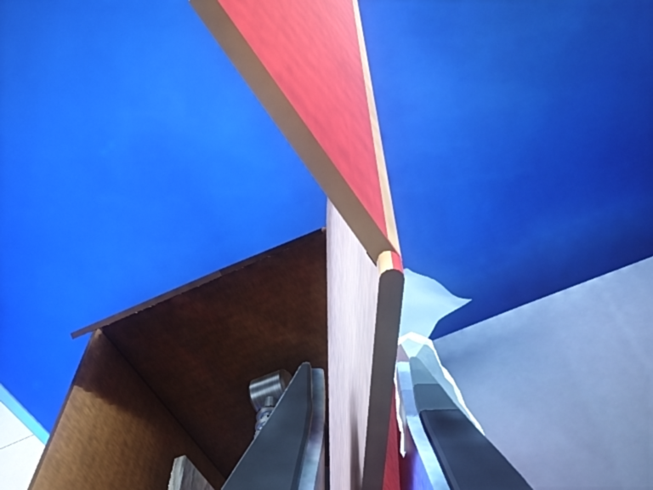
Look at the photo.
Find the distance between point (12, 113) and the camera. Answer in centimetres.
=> Point (12, 113) sits about 39.5 centimetres away.
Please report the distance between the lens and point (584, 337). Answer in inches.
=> Roughly 16.7 inches from the viewpoint.
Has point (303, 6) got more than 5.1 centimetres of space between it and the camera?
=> yes
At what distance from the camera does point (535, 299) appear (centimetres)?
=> 46.7 centimetres from the camera.
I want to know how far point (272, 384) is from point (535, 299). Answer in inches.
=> Straight line: 8.4 inches.
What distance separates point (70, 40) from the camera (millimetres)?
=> Approximately 375 millimetres.
